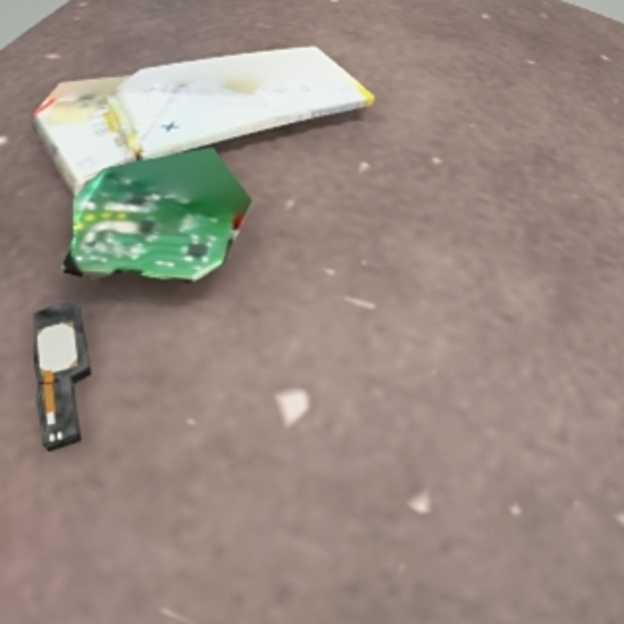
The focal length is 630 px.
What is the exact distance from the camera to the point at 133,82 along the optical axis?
24.3 centimetres

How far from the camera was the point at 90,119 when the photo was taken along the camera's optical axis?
0.234m

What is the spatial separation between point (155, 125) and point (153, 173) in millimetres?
34

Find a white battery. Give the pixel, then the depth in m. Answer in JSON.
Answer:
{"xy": [290, 94], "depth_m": 0.241}

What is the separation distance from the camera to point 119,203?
19.2cm

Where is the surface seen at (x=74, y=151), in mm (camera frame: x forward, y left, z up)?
(221, 89, 61)

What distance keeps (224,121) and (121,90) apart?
0.165 feet

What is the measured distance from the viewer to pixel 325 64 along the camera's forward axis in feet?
0.845

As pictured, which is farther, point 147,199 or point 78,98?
point 78,98

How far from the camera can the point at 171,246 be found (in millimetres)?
181

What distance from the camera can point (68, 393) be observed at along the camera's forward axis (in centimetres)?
16.0

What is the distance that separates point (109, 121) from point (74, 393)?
120mm

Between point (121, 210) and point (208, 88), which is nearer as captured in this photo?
point (121, 210)

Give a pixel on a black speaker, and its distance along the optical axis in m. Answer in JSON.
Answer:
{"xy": [58, 389], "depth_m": 0.162}

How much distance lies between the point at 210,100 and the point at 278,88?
28mm

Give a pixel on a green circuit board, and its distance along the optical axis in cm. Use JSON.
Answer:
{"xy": [127, 220], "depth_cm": 18.7}

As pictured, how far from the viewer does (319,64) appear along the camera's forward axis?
0.844ft

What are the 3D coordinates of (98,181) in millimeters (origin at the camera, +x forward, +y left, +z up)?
(198, 70, 44)

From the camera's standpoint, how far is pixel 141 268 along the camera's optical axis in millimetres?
175
